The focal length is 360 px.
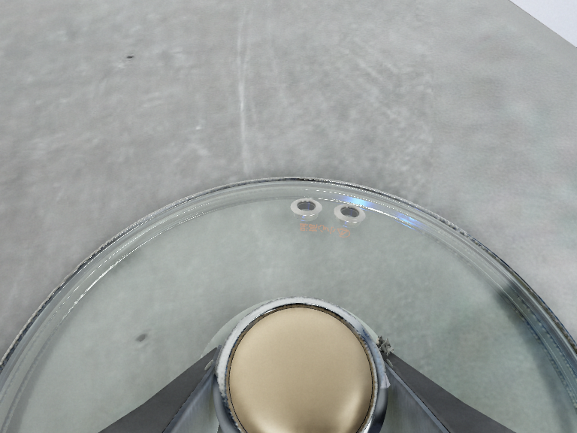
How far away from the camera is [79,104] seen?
0.265 meters

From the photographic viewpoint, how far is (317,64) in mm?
296

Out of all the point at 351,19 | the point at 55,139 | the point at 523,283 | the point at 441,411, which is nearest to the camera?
the point at 441,411

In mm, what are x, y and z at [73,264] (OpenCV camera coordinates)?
(-111, 25, 187)

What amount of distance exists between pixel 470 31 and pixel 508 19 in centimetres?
4.8

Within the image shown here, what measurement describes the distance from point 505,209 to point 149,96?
0.251m

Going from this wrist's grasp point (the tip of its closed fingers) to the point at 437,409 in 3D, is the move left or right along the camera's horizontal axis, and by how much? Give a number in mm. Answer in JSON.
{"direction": "right", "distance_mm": 29}

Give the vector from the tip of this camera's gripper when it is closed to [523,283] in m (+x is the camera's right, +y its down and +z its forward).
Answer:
(0.104, -0.016, 0.048)

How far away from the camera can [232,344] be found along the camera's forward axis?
98 mm

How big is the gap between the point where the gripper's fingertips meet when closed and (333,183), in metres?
0.111

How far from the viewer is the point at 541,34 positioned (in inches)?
12.78

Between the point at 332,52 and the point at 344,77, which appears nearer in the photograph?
the point at 344,77

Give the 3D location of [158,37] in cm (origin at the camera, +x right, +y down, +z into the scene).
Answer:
(-11.5, -15.7, 32.0)

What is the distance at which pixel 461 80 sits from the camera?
0.283 m

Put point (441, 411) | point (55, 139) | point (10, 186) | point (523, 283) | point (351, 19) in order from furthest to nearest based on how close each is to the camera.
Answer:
point (351, 19), point (55, 139), point (10, 186), point (523, 283), point (441, 411)

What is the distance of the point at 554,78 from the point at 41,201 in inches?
14.67

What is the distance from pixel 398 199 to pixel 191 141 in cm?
13.8

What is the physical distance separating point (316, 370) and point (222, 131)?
19.1 centimetres

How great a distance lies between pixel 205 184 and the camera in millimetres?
220

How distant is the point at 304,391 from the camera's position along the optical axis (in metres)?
0.089

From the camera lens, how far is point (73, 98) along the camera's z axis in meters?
0.270

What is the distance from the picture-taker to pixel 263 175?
0.735 feet

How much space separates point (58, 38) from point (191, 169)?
211 millimetres

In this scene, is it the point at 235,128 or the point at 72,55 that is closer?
the point at 235,128

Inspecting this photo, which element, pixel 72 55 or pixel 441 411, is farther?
pixel 72 55

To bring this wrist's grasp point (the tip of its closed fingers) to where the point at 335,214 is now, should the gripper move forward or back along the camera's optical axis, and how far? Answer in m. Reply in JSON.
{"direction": "forward", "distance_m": 0.058}

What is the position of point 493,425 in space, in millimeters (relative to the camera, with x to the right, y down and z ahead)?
(40, 41, 72)
